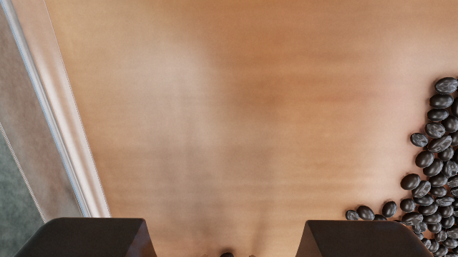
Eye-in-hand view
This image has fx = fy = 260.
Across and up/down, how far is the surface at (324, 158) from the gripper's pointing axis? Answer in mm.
47 right; 65 up
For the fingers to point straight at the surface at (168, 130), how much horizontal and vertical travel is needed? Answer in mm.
28 left; 80 up
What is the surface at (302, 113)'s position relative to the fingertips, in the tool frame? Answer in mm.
34 right; 88 up; 6 forward
